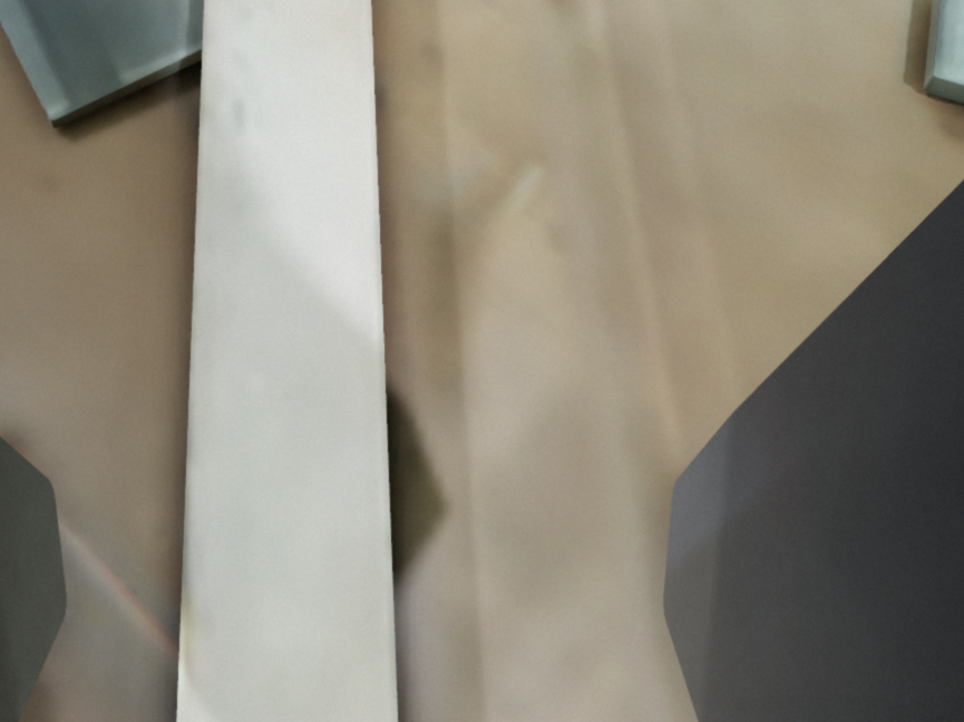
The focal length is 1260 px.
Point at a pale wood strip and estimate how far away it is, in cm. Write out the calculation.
Pixel: (318, 497)
Endpoints: (191, 320), (383, 320)
Size in the image = 383 − 191 = 192 px
Real size ≈ 2.1 cm
Distance = focal length × real size / size in the image = 1260 × 2.1 / 192 = 13.8 cm
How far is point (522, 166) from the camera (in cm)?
15.5
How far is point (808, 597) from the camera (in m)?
0.066
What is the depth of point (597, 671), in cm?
13.0
